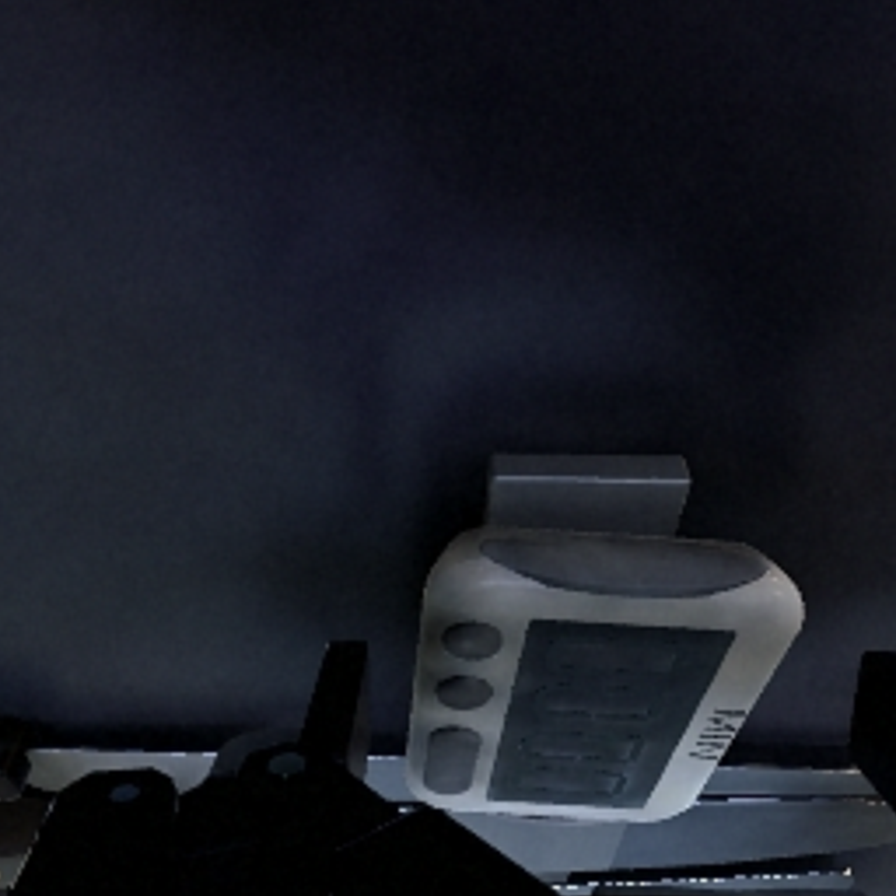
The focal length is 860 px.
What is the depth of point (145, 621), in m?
0.185
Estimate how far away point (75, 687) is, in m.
0.203
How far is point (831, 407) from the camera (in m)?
0.144
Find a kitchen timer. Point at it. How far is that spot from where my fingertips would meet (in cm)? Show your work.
Where the fingertips would meet: at (596, 664), depth ≈ 16.5 cm
Kitchen timer: at (502, 701), depth ≈ 15.5 cm
Forward = object depth - fingertip depth = 15.5 - 16.5 = -1.0 cm
Right of the fingertips ≈ -1.9 cm
Down from the fingertips ≈ 0.5 cm
Total distance = sqrt(forward^2 + right^2 + down^2) = sqrt((-1.0)^2 + (-1.9)^2 + 0.5^2) = 2.2 cm
